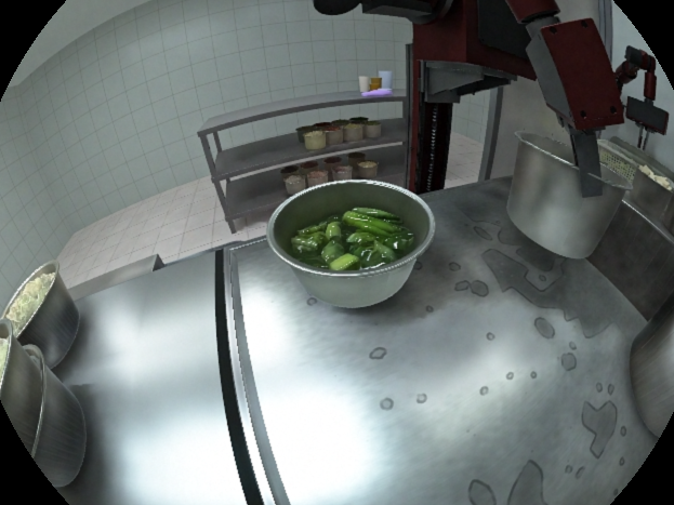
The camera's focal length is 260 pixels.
Camera distance of pixel 113,281, in inches?
From where the picture was taken, pixel 113,281 is about 19.2 inches away.
Camera distance of pixel 254,486, in inches?
From where the picture was taken, pixel 254,486 is about 5.0 inches away.
Camera distance of pixel 570,151, in inches?
From where the picture was taken, pixel 570,151 is about 9.8 inches away.
Camera distance of pixel 361,292, in inches?
From where the picture was taken, pixel 361,292 is about 8.6 inches away.
